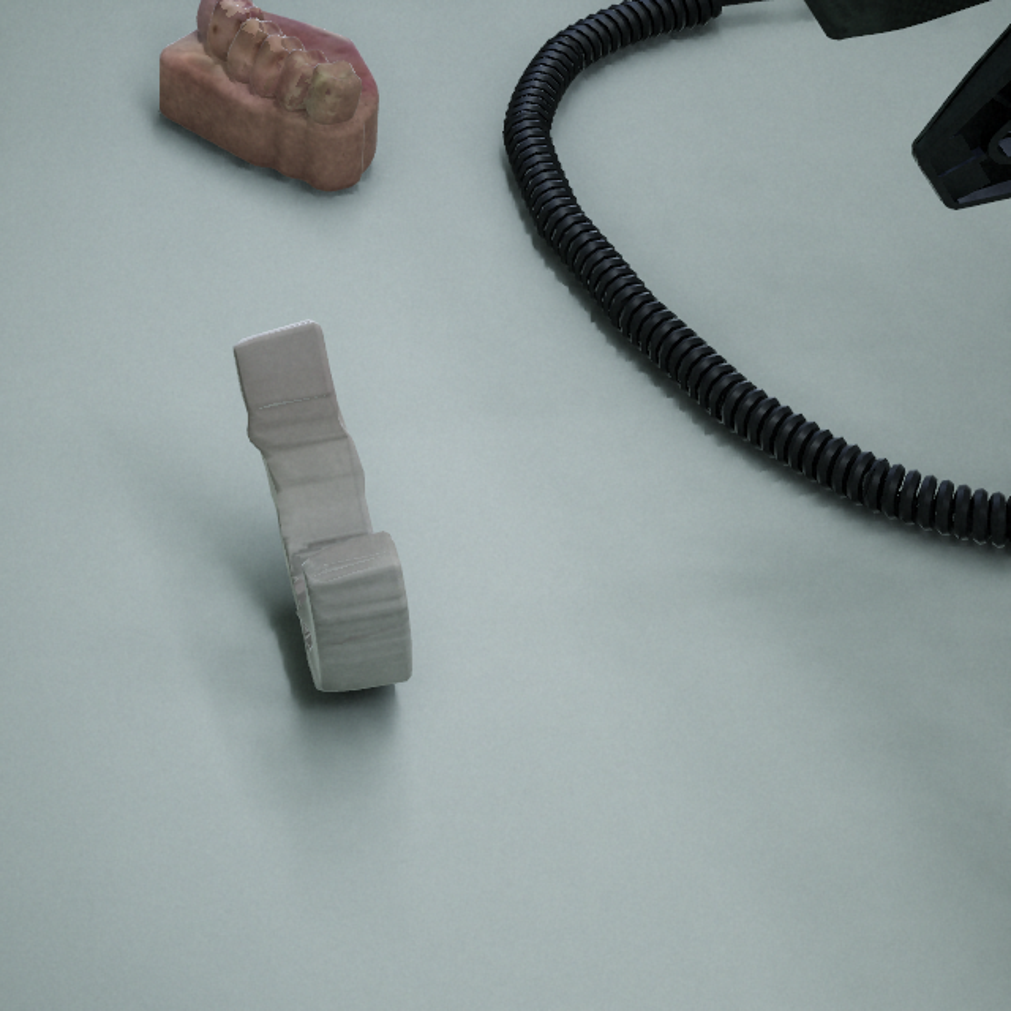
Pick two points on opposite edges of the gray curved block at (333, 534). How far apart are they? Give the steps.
Actual size ≈ 6.7 cm
Edge pixels: (278, 328), (374, 687)
Apparent size = sqrt((374 - 278)^2 + (687 - 328)^2) = 372 px
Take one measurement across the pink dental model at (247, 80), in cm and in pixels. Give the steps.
Actual size ≈ 5.1 cm
Edge pixels: (164, 48), (377, 130)
Apparent size = sqrt((377 - 164)^2 + (130 - 48)^2) = 228 px
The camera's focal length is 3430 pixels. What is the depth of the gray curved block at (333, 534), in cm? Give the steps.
Depth = focal length * actual size / apparent size = 3430 * 6.7 / 372 = 61.8 cm
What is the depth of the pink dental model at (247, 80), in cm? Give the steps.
Depth = focal length * actual size / apparent size = 3430 * 5.1 / 228 = 76.7 cm
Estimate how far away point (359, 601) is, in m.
0.569
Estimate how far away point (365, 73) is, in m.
0.734
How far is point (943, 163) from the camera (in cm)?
54.8
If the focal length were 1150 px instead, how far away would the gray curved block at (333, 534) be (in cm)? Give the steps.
Depth = focal length * actual size / apparent size = 1150 * 6.7 / 372 = 20.7 cm
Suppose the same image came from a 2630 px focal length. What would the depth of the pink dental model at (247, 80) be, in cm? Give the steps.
Depth = focal length * actual size / apparent size = 2630 * 5.1 / 228 = 58.8 cm
